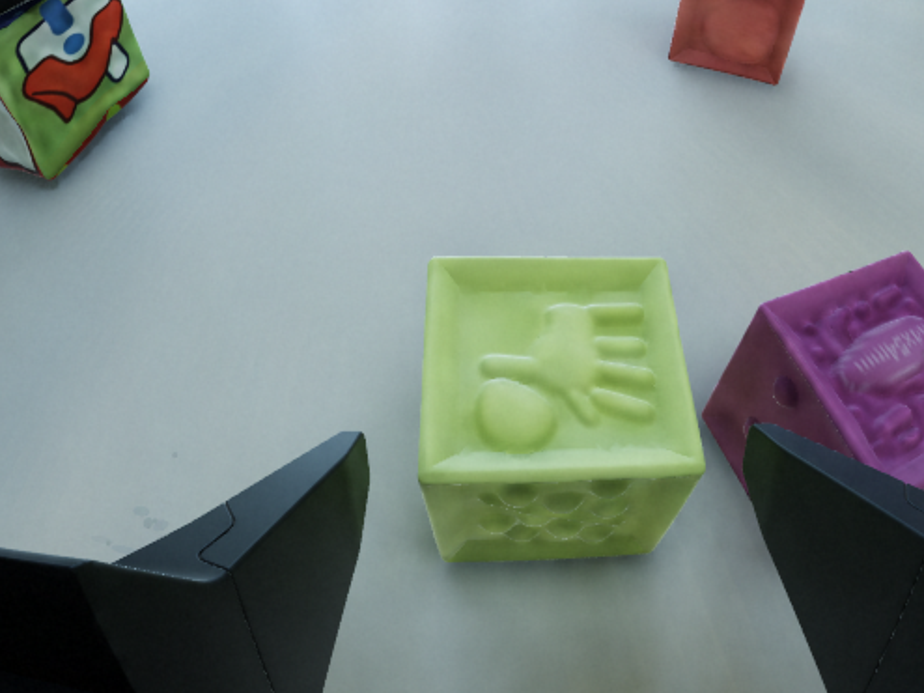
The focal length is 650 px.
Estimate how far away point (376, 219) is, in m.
0.218
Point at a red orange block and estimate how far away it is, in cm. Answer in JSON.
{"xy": [747, 17], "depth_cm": 24.8}
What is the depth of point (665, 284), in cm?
13.8
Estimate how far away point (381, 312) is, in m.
0.198
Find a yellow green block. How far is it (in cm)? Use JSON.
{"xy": [574, 423], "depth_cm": 12.5}
